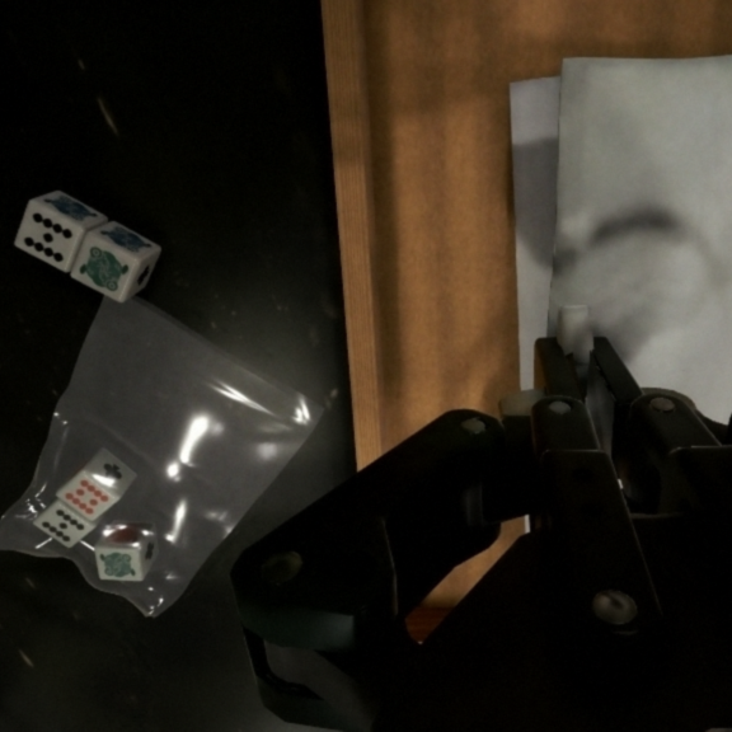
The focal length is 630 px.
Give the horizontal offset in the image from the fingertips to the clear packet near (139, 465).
137 mm left
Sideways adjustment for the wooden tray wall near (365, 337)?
58 mm left
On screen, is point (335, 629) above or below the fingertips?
Below
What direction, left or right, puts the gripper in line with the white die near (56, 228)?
Left
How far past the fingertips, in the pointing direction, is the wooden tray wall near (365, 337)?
13 mm
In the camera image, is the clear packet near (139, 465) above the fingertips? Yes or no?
No
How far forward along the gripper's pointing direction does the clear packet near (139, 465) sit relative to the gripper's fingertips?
21 mm
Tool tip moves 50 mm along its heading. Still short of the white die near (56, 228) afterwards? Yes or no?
No
